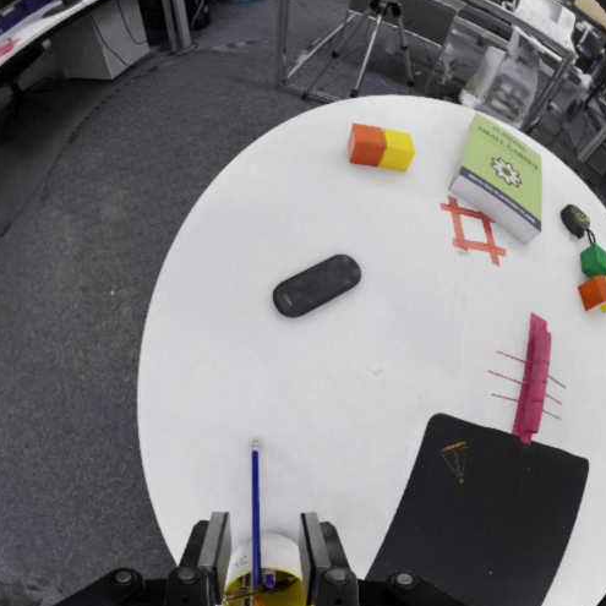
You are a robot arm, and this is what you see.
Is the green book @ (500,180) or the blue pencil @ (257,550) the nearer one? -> The blue pencil is nearer.
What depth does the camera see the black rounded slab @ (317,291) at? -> Estimated at 39.6cm.
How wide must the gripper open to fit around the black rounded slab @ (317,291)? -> About 4.9cm.
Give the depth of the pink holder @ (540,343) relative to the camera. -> Roughly 36.0cm.
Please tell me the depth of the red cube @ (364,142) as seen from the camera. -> Close to 44.1cm.
